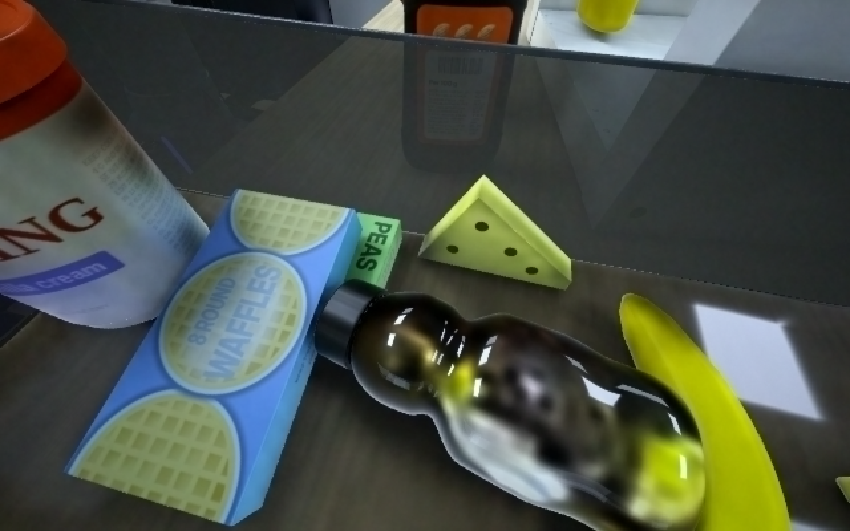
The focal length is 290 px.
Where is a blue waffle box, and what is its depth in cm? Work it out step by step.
Location: (231, 309)
Edges: (155, 321), (307, 377)
Size in pixels = √((307 − 155)² + (377 − 321)²) = 162 px
True size ≈ 7.1 cm
Distance from the camera = focal length × true size / size in pixels = 290 × 7.1 / 162 = 12.7 cm
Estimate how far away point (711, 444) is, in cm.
10.7
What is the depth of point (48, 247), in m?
0.111
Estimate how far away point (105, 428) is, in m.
0.111
